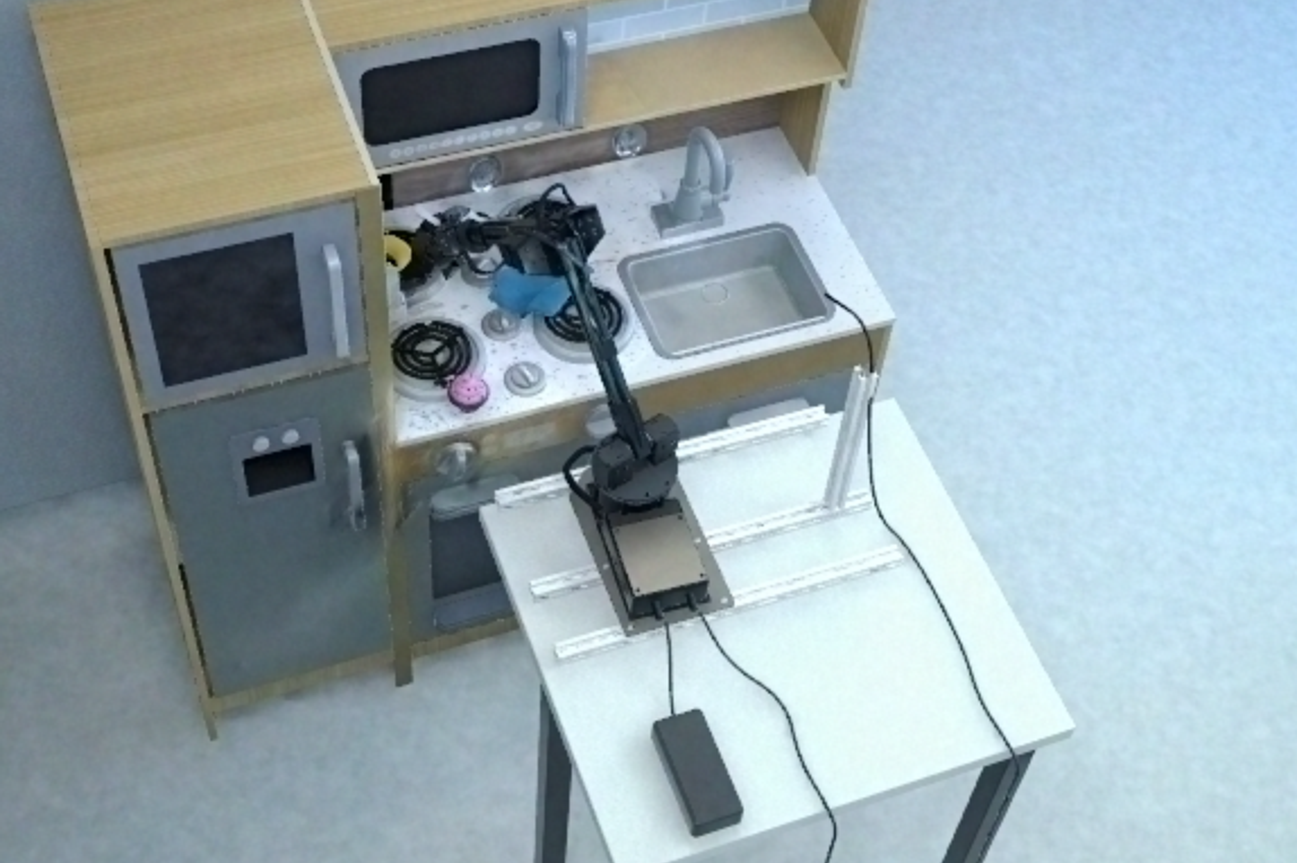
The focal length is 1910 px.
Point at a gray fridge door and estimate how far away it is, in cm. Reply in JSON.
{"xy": [294, 486], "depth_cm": 235.8}
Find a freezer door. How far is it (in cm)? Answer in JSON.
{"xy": [211, 326], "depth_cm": 208.3}
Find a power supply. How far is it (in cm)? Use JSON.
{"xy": [676, 746], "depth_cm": 202.8}
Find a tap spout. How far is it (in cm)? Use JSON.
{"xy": [697, 136], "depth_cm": 249.0}
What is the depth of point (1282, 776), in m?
2.880
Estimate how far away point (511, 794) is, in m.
2.744
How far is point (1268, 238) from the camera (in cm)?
358.5
